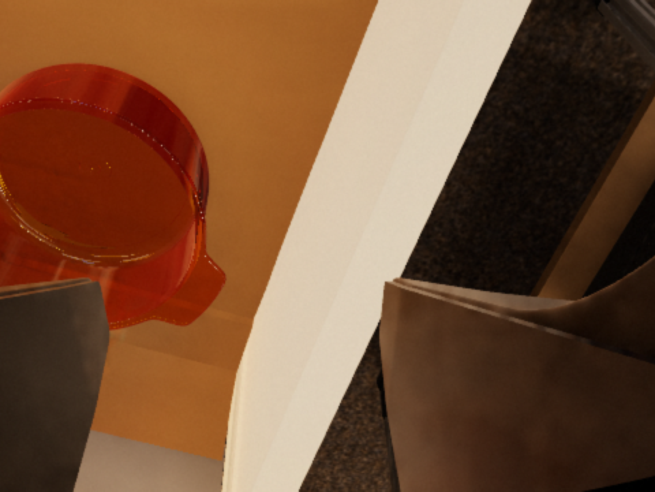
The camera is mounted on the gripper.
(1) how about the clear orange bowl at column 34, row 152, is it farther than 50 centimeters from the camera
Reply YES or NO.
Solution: NO
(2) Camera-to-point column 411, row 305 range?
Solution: 10.0 centimeters
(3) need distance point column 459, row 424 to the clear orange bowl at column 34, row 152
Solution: 25.2 centimeters
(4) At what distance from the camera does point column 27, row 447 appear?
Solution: 9.3 centimeters
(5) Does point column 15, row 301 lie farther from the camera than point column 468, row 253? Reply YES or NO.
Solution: NO
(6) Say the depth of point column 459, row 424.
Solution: 7.9 centimeters
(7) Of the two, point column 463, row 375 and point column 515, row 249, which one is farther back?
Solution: Point column 515, row 249
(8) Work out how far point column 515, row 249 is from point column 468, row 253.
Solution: 4.3 centimeters
